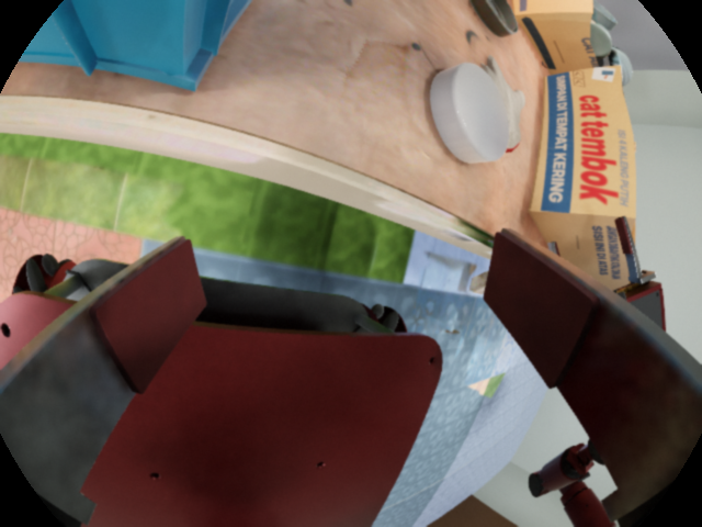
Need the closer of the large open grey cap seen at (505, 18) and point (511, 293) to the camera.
point (511, 293)
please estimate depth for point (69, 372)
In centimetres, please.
2.6
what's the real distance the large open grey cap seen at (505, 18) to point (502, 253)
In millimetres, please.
561
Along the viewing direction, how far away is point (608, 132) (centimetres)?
26.9
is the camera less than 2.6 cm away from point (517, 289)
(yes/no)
no
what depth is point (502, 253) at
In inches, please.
2.7
